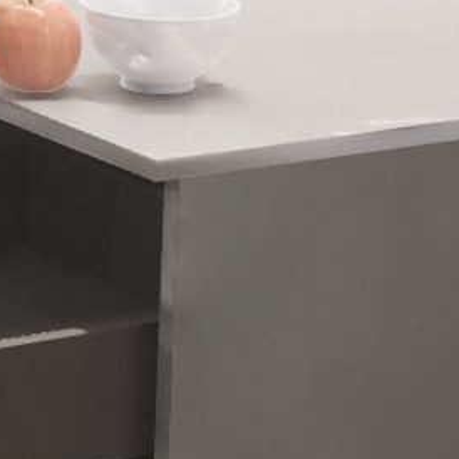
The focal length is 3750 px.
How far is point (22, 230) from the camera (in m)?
3.427
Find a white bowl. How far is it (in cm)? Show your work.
Position in the image: (123, 20)
Opposite edges: (90, 40), (229, 40)
Size in pixels = 229 - 90 = 139 px
Actual size ≈ 11.0 cm
Distance = focal length * actual size / size in pixels = 3750 * 11.0 / 139 = 296.8 cm
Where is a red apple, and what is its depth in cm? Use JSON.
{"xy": [24, 25], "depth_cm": 296.2}
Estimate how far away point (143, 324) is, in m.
2.883
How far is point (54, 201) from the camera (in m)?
3.380
